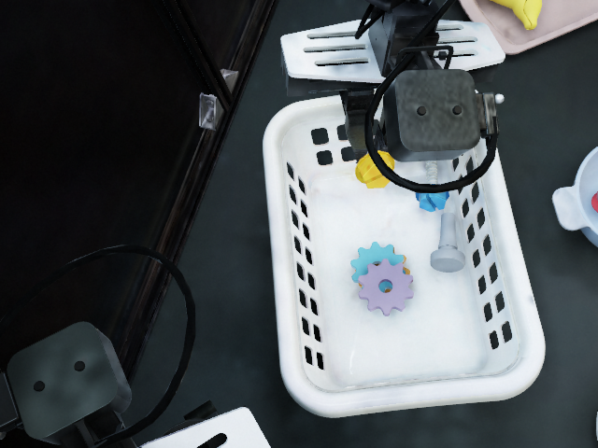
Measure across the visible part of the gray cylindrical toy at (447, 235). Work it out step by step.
Actual size ~ 5.9 cm
Opposite edges: (447, 212), (447, 272)
Size in the image = 272 - 212 = 60 px
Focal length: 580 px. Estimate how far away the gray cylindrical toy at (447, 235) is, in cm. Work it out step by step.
Distance = focal length * actual size / size in the image = 580 * 5.9 / 60 = 57.0 cm
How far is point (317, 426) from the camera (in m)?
0.541
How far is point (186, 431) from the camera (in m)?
0.325
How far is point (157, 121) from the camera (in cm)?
56.3
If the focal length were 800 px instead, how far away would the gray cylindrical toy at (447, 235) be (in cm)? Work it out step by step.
Distance = focal length * actual size / size in the image = 800 * 5.9 / 60 = 78.7 cm
